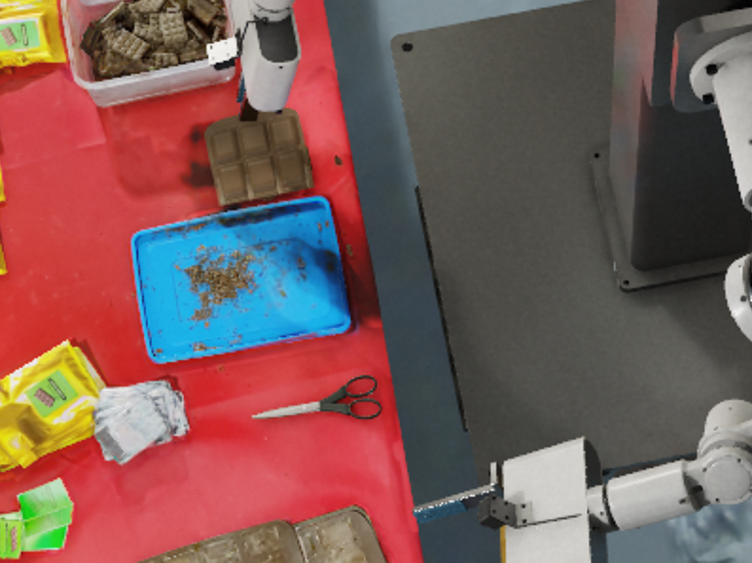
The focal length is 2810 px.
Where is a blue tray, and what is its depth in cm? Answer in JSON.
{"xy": [286, 292], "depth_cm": 313.5}
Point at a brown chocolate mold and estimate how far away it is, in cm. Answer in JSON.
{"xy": [254, 167], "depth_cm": 319.0}
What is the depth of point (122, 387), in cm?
308.4
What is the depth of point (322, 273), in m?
3.142
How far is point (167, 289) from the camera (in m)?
3.145
